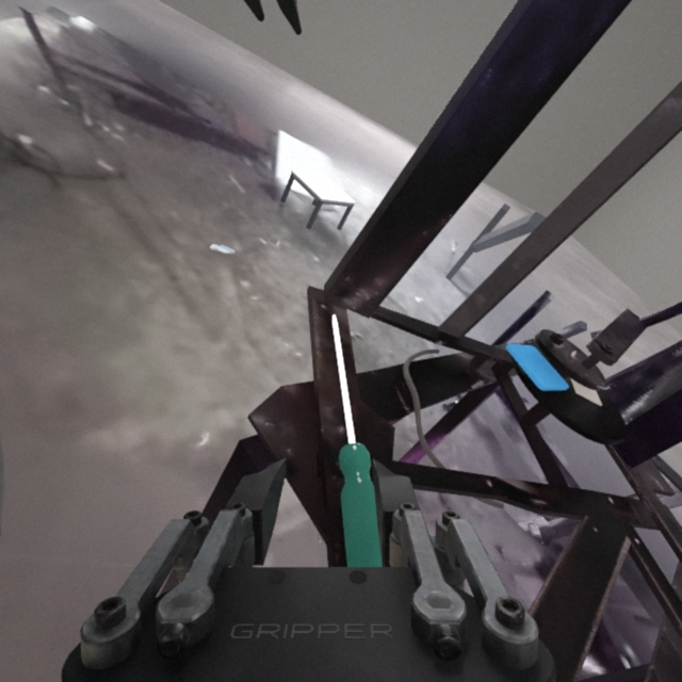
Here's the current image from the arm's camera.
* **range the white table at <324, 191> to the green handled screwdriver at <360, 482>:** 178.5 cm
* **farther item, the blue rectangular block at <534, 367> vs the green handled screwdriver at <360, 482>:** The blue rectangular block
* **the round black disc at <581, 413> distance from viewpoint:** 34.9 cm
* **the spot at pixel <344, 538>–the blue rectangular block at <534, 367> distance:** 24.9 cm
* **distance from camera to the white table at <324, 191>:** 182.5 cm
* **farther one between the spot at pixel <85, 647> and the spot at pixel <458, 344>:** The spot at pixel <458, 344>
